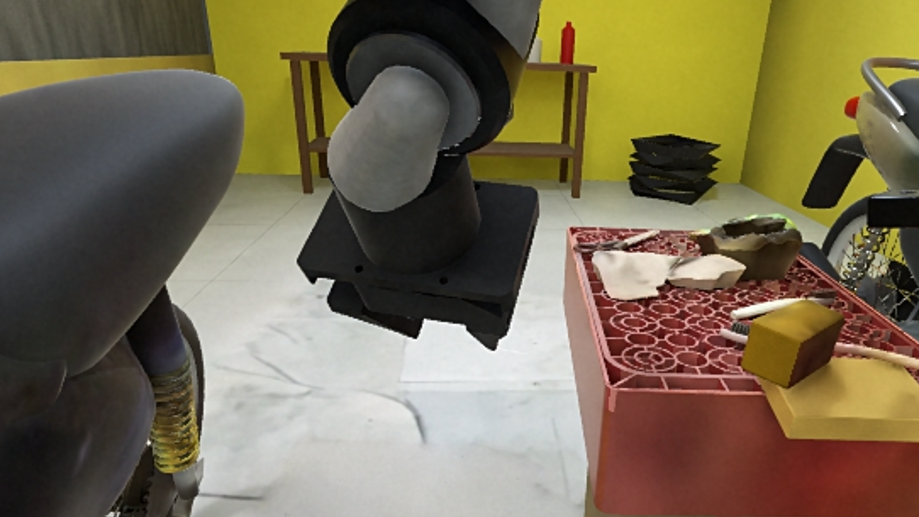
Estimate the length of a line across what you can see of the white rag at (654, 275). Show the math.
Actual size ≈ 15.8 cm
Edges: (597, 275), (740, 275)
Apparent size = 740 − 597 = 143 px
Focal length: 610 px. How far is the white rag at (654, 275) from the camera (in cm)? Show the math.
Depth = focal length × actual size / apparent size = 610 × 15.8 / 143 = 67.4 cm
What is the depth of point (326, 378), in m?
1.683
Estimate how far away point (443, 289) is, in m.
0.265
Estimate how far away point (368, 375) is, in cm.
171.0
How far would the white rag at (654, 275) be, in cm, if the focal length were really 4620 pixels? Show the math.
Depth = focal length × actual size / apparent size = 4620 × 15.8 / 143 = 510.5 cm
